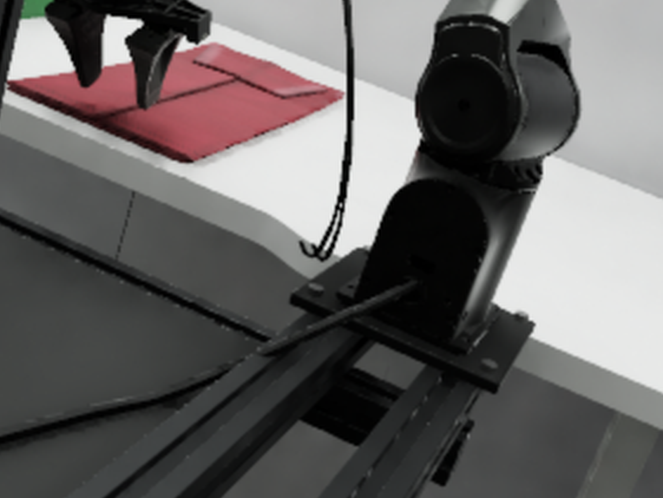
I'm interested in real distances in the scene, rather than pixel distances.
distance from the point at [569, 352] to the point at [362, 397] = 199 mm
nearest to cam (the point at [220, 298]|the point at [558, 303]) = the point at [558, 303]
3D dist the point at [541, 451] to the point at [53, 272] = 935 mm
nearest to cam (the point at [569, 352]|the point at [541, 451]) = the point at [569, 352]
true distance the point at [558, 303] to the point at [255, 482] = 836 mm
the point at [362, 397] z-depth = 609 mm
